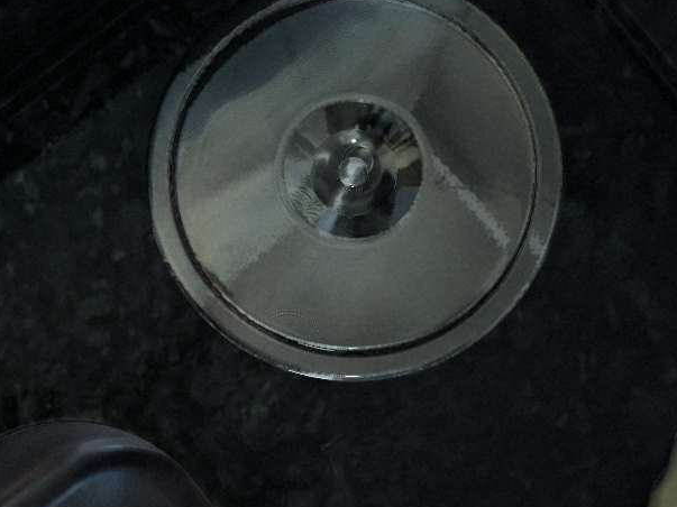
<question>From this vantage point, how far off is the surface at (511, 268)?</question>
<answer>0.671 metres.</answer>
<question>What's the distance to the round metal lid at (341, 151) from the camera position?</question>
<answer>0.688 metres.</answer>
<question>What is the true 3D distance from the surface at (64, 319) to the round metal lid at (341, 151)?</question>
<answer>0.183 metres.</answer>
